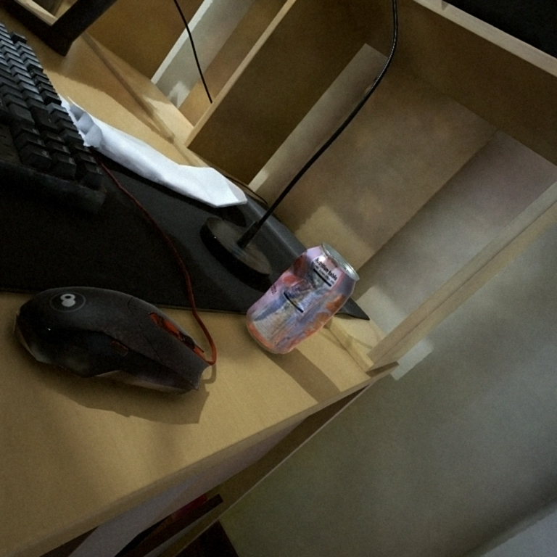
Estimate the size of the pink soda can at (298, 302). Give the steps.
True span ~ 13.0 cm
Opposite edges: (259, 344), (342, 258)
Apparent span = sqrt((342 - 259)**2 + (344 - 258)**2) = 120 px
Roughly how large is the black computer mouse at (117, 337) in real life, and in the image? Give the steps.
True span ~ 11.6 cm
Opposite edges: (15, 319), (203, 352)
Apparent span = sqrt((203 - 15)**2 + (352 - 319)**2) = 191 px
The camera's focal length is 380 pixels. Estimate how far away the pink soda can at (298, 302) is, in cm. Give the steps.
Depth = focal length * true span / apparent span = 380 * 13.0 / 120 = 41.2 cm
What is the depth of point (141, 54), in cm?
120.7
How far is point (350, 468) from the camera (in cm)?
84.7
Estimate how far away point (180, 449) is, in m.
0.224
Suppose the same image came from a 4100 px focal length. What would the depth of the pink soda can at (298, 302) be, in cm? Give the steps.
Depth = focal length * true span / apparent span = 4100 * 13.0 / 120 = 444.2 cm
